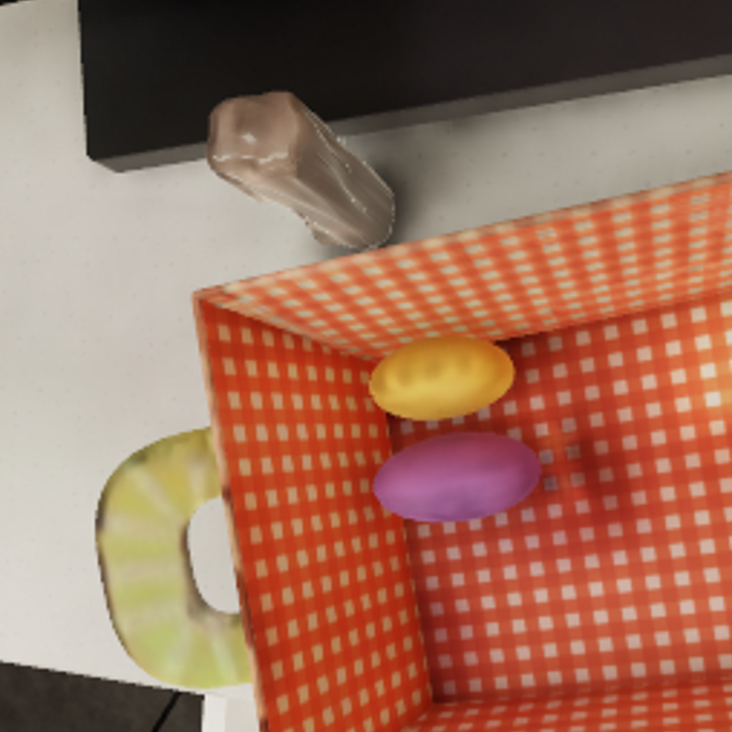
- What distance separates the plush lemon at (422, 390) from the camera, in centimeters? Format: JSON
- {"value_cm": 30.9}
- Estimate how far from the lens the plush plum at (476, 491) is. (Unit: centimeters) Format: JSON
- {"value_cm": 29.7}
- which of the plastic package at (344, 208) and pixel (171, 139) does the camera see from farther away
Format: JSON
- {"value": "pixel (171, 139)"}
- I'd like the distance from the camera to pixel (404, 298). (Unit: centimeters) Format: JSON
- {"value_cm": 29.5}
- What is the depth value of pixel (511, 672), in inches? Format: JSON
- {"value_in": 13.0}
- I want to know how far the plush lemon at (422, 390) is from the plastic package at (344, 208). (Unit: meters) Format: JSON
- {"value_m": 0.070}
